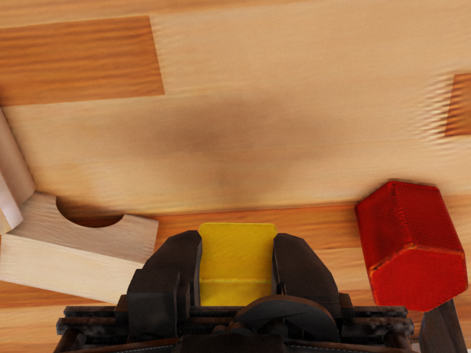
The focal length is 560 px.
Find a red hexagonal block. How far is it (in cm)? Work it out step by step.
Position in the image: (421, 221)
Endpoints: (398, 181), (426, 311)
Apparent size = √((426 − 398)² + (311 − 181)²) = 133 px
Actual size ≈ 5.6 cm
Depth = focal length × actual size / apparent size = 560 × 5.6 / 133 = 23.6 cm
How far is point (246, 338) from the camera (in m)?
0.14
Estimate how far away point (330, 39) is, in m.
0.20
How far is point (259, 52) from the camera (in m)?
0.20
